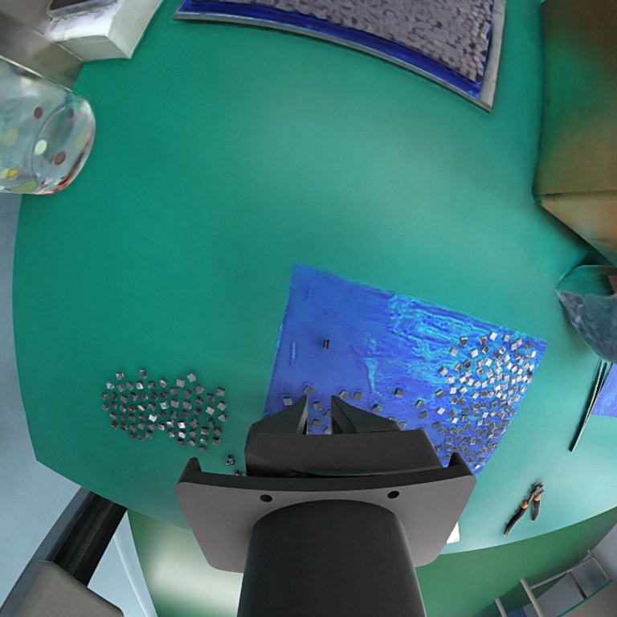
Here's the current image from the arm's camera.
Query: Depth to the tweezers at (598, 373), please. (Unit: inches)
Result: approx. 8.6in
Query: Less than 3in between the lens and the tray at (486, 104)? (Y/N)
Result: N
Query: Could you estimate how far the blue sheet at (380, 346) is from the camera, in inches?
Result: approx. 8.1in
